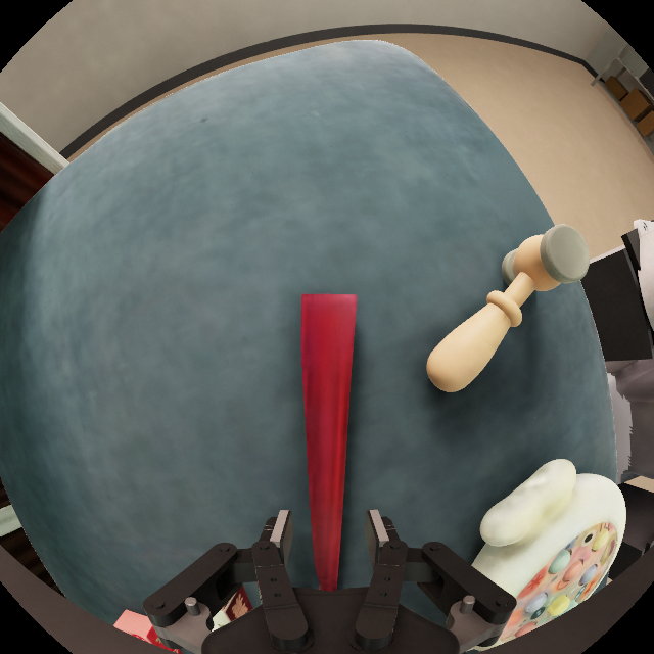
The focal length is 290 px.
Which way, and how far, should the hand shift sideways to be centered on the spot at (242, 466), in centimetres? Leave out the unit. Positive means left. Answer: +5.8
Which way, and how far, should the hand shift sideways to be centered on the spot at (561, 301), in centimetres? Leave out the unit. Use signs: + is left. Answer: -19.8
Which way, and how far, should the hand shift sideways to be centered on the spot at (475, 189), in centimetres? Leave out the unit. Use signs: + is left. Answer: -12.2
Still short of the spot at (561, 301) after the jaws advance 1cm straight ahead? (yes/no) Answer: Yes
How far in the gripper's pointing direction does the spot at (475, 189) lie beyond the fingertips, in centimetres? Leave out the unit. Answer: 2.7
tcp to the spot at (242, 466) along the approach axis, how far
Report lengths in centimetres. Leave out the unit. Answer: 2.5
